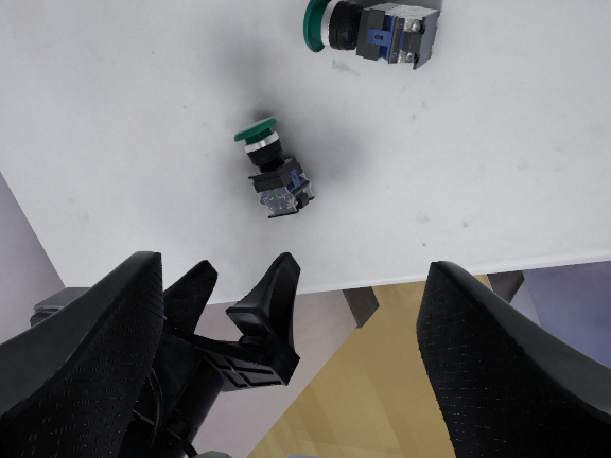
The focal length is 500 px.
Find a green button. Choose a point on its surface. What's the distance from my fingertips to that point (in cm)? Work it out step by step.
Where the fingertips would meet: at (297, 283), depth ~ 12.5 cm
Green button: at (286, 190), depth ~ 40.2 cm
Ahead = object depth - fingertip depth = 40.2 - 12.5 = 27.7 cm
Right of the fingertips ~ -0.4 cm
Down from the fingertips ~ -4.4 cm
Straight-line distance = sqrt(ahead**2 + right**2 + down**2) = sqrt(27.7**2 + (-0.4)**2 + (-4.4)**2) = 28.1 cm
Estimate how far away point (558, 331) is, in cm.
90.5
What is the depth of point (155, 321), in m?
0.119
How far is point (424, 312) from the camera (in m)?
0.124
